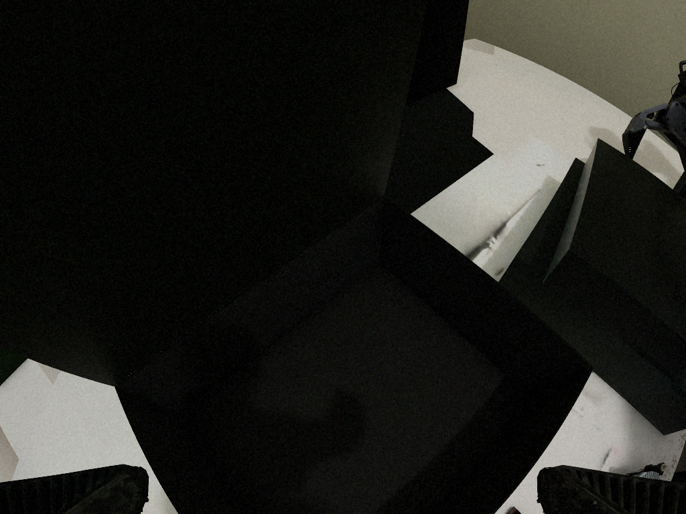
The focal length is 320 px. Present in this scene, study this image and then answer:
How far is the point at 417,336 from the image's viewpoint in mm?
326

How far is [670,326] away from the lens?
6.92 inches

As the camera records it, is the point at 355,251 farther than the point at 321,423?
Yes

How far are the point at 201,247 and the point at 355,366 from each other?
0.671ft

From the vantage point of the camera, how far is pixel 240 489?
0.781 feet

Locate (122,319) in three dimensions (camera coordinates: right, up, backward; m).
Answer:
(-0.132, -0.037, -0.157)

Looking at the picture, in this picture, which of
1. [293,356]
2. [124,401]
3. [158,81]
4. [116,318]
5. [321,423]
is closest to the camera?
[158,81]

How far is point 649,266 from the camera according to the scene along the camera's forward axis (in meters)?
0.213

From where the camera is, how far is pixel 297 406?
0.946ft

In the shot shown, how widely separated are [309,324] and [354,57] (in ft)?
0.880

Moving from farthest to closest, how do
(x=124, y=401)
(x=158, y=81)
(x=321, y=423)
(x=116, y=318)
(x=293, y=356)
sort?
(x=293, y=356) → (x=321, y=423) → (x=124, y=401) → (x=116, y=318) → (x=158, y=81)

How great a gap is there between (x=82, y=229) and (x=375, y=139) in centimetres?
18.7

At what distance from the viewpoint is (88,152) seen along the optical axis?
8.5cm

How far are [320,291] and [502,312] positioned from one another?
17.8 cm

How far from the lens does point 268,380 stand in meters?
0.304

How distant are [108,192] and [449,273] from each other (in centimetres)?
26.3

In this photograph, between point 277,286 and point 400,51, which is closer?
point 400,51

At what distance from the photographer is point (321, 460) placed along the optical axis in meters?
0.257

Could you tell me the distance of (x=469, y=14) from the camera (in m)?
1.080

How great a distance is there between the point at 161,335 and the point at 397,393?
0.723 ft

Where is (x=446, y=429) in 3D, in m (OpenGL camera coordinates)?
(0.100, -0.167, -0.267)

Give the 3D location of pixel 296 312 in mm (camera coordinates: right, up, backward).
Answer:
(-47, -57, -319)

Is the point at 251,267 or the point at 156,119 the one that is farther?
the point at 251,267
